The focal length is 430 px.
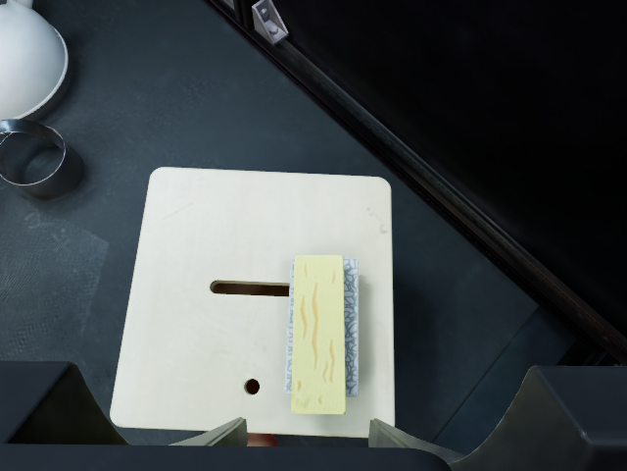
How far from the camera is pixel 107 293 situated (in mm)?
355

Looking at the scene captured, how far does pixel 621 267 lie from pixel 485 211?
112 mm

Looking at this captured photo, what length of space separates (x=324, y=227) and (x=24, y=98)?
1.014 feet

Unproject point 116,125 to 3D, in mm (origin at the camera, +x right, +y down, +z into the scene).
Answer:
(-185, -103, 404)

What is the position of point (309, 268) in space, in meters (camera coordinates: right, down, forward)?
(-0.002, 0.017, 0.219)

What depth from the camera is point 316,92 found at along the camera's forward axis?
40.1cm

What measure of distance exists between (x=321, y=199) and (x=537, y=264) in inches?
8.00

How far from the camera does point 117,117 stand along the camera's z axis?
1.335 ft

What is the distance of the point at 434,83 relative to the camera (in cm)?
31.1

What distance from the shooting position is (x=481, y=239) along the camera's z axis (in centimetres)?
36.0

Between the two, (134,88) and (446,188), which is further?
(134,88)

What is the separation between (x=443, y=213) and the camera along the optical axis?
14.91 inches

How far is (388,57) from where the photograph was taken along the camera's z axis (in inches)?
12.97

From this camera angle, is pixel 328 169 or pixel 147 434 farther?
pixel 328 169

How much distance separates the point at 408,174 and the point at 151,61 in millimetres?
276

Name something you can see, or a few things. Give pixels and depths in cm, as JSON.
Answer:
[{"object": "dark open cylinder", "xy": [63, 179], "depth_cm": 36.3}, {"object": "yellow block", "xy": [320, 384], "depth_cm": 20.2}]

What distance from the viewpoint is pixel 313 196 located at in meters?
0.267

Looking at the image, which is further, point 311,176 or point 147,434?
point 147,434
